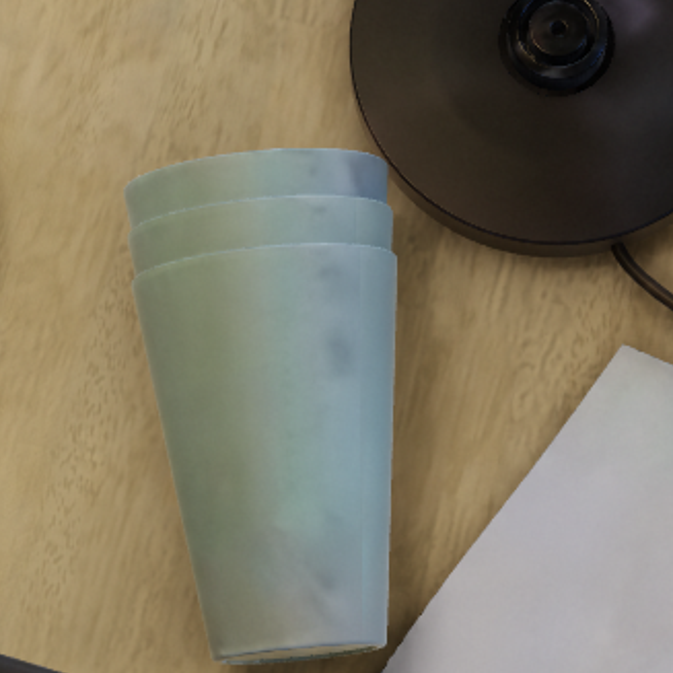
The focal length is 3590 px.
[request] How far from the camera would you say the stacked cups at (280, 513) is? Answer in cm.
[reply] About 114.0 cm
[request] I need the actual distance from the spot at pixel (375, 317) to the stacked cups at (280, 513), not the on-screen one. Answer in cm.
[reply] About 7.2 cm
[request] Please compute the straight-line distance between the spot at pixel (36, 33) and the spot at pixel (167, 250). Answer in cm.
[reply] About 13.8 cm
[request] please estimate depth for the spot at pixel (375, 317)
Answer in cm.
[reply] About 116.1 cm
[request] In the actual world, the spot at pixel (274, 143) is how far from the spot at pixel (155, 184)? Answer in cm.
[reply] About 9.4 cm
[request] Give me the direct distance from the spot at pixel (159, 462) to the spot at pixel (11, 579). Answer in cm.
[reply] About 6.4 cm
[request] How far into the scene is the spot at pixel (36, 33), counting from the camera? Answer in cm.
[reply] About 126.0 cm
